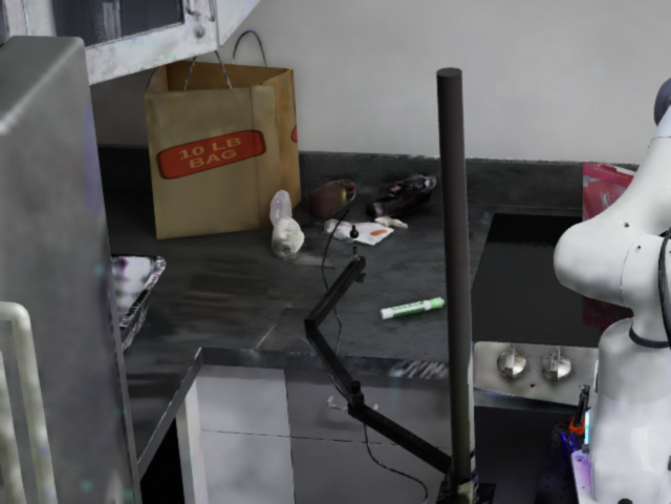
Depth-wise, which is further back, the dark glossy package near [394, 196] or the stove knob near [556, 366]?
Answer: The dark glossy package is the more distant one.
Please report the distance between the lens and the green marker near [398, 309]. I need it in m. A rough figure will do.
Answer: The camera is 3.3 m from the green marker near [398, 309].
Determine whether the point at [77, 445] or the dark maroon package near [326, 204] is closer to the camera.
Answer: The point at [77, 445], by the look of it.
Say the depth of the paper bag near [241, 166]. I need it in m. A rough figure will do.
Answer: I'd estimate 3.6 m.
Work out how far the stove knob near [556, 366] is from the dark maroon package near [326, 204]. I need it in m. A rough figure will do.
Answer: Just about 0.8 m.
